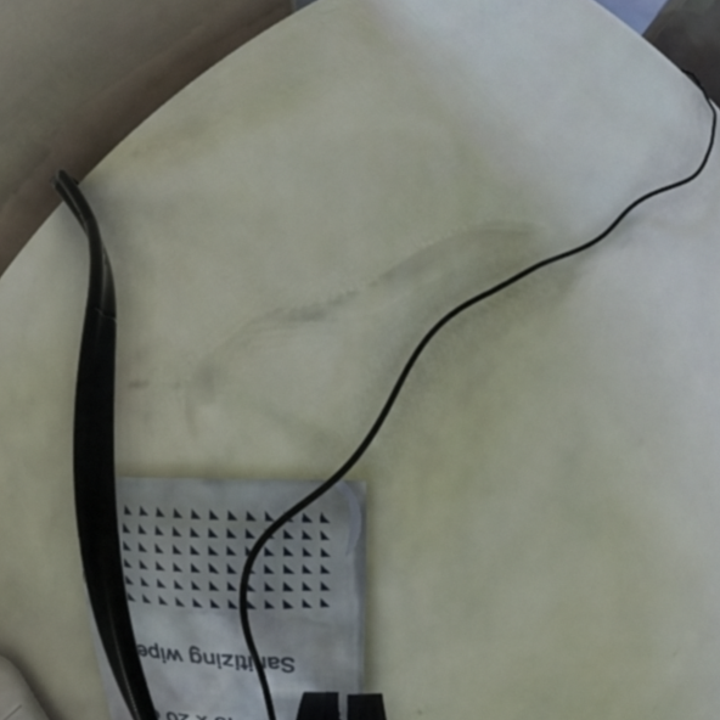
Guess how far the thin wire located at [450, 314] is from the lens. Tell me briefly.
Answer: About 3.5in.
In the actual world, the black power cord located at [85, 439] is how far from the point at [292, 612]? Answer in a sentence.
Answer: I'd say 2.3in.
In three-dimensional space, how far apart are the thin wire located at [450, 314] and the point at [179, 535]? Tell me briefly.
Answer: 2.8in or so.
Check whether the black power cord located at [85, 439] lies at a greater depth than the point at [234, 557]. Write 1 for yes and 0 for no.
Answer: 0
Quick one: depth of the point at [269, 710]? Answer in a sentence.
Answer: Its depth is about 2.3in.
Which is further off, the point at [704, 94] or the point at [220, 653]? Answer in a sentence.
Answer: I'd go with the point at [704, 94].
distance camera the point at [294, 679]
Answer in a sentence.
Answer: I'd say 3.2in.
